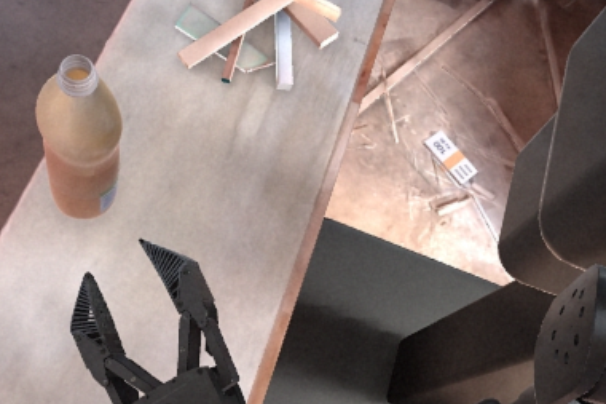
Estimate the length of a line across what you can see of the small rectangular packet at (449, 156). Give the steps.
Physical size: about 17.2 cm
Edges: (432, 137), (468, 178)
Apparent size = sqrt((468 - 432)^2 + (178 - 137)^2) = 55 px
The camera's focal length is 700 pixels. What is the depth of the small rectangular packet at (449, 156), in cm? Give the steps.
Depth = focal length * physical size / apparent size = 700 * 17.2 / 55 = 218.9 cm
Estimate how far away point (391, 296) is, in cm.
160.9
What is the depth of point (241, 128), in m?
1.01
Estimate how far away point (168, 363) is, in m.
0.86
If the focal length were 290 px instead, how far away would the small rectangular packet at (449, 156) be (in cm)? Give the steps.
Depth = focal length * physical size / apparent size = 290 * 17.2 / 55 = 90.7 cm
